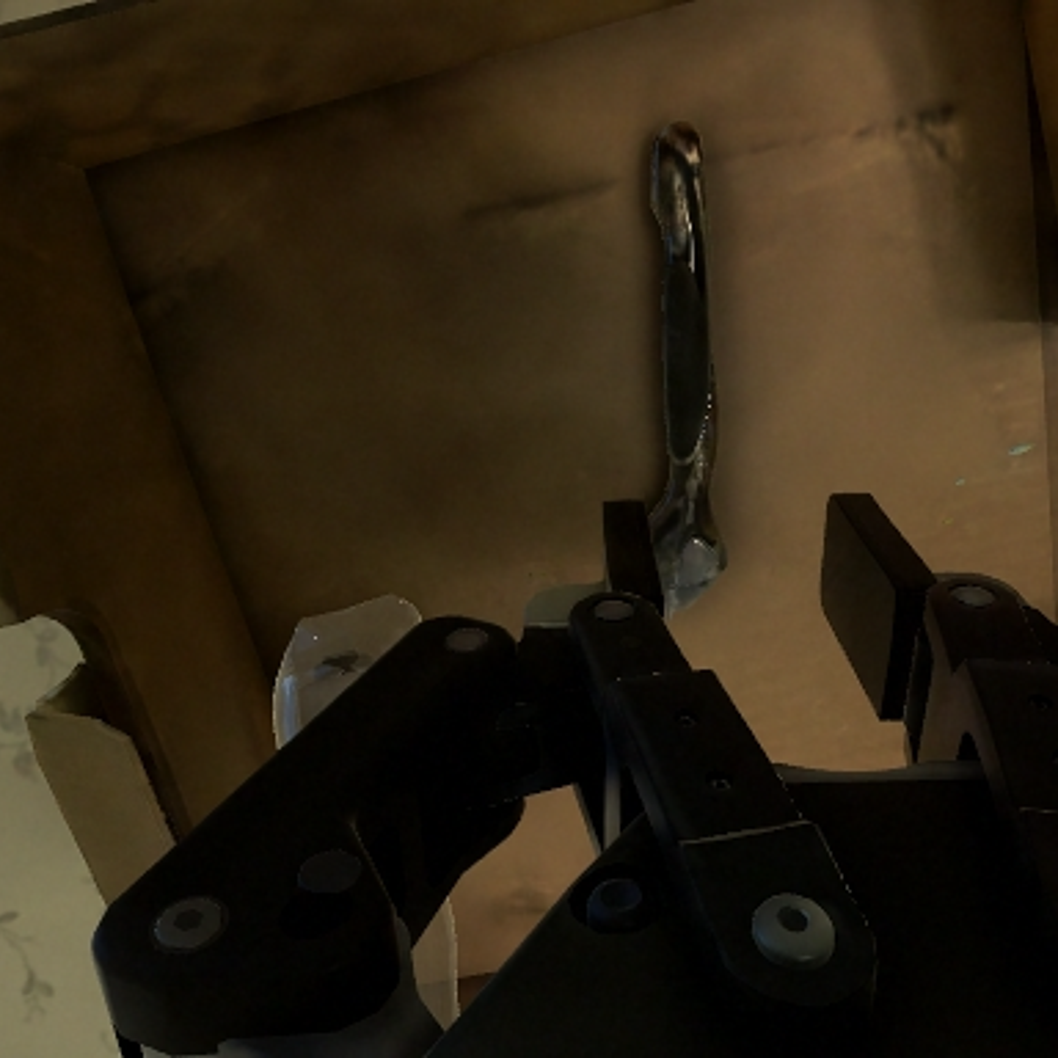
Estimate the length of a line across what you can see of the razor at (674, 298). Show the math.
Real size: about 12.7 cm
Edges: (666, 127), (691, 605)
Size in the image = sqrt((691 - 666)^2 + (605 - 127)^2) = 479 px
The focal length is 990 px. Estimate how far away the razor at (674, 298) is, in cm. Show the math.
Distance = focal length * real size / size in the image = 990 * 12.7 / 479 = 26.2 cm
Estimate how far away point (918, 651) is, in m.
0.13
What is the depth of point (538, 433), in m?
0.28
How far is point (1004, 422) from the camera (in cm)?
28.0
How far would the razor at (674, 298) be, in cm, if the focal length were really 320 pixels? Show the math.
Distance = focal length * real size / size in the image = 320 * 12.7 / 479 = 8.5 cm
